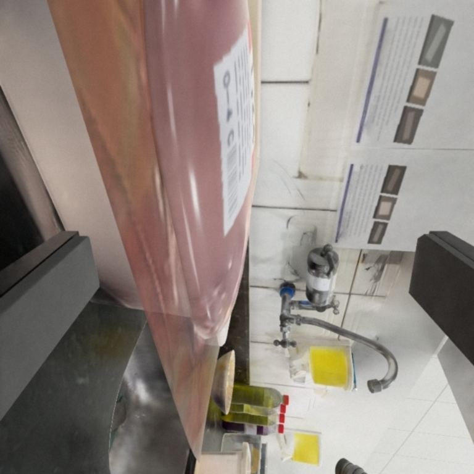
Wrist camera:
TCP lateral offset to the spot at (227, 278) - 1 cm to the left
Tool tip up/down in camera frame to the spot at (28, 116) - up
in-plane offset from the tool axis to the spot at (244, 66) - 0 cm to the left, 5 cm up
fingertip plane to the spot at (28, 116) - 13 cm
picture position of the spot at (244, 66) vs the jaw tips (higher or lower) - higher
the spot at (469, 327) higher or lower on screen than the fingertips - lower
